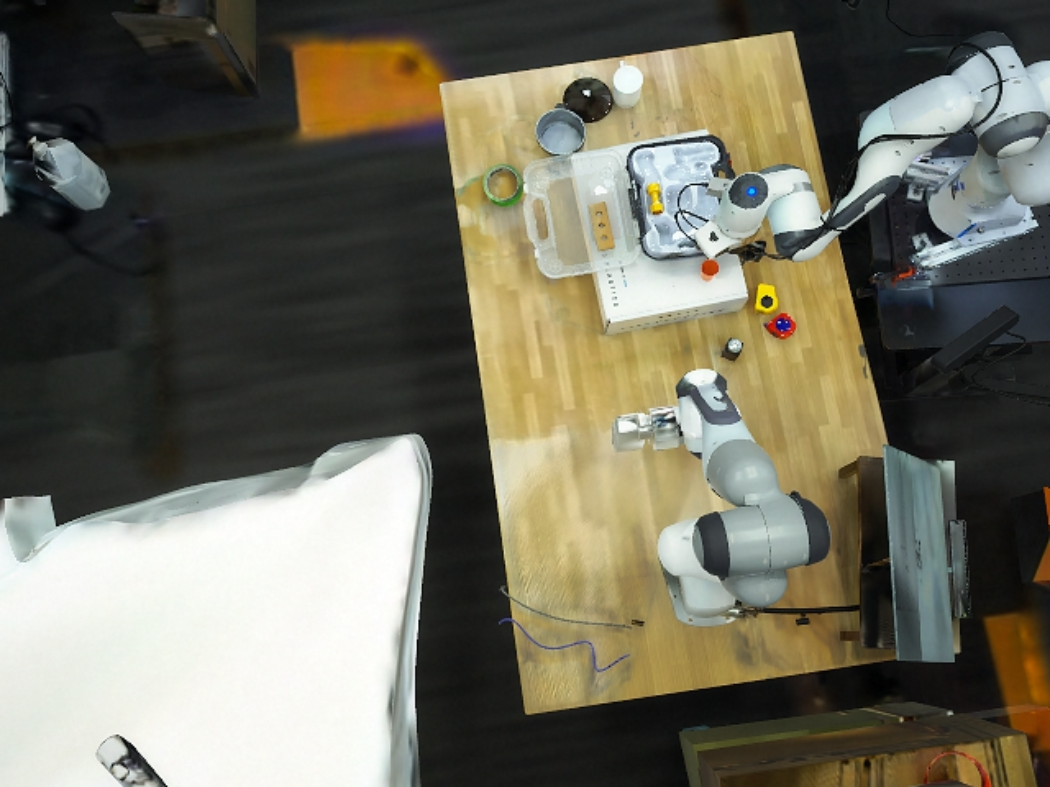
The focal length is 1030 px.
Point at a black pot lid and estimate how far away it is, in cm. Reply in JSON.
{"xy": [593, 90], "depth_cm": 259.1}
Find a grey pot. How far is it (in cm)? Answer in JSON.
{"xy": [560, 133], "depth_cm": 258.2}
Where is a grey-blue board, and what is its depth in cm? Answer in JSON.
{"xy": [911, 584], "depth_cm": 195.8}
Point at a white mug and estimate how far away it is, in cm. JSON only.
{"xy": [630, 82], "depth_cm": 252.0}
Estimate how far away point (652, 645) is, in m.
2.309
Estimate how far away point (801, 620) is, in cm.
225.8
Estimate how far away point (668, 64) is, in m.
2.619
